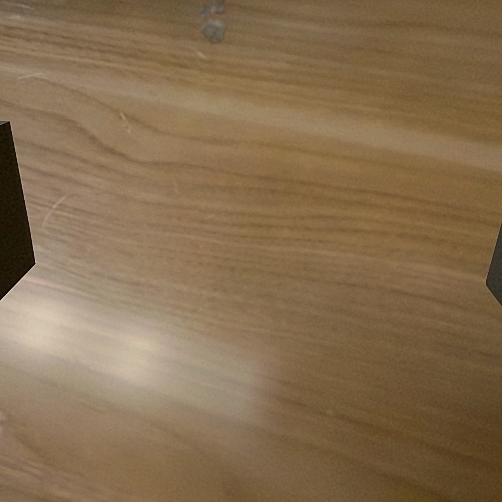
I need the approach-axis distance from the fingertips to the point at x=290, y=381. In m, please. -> 0.092
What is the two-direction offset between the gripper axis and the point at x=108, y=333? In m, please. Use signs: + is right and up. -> [-0.076, -0.106]
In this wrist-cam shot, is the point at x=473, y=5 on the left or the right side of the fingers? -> right
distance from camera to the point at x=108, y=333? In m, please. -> 0.237
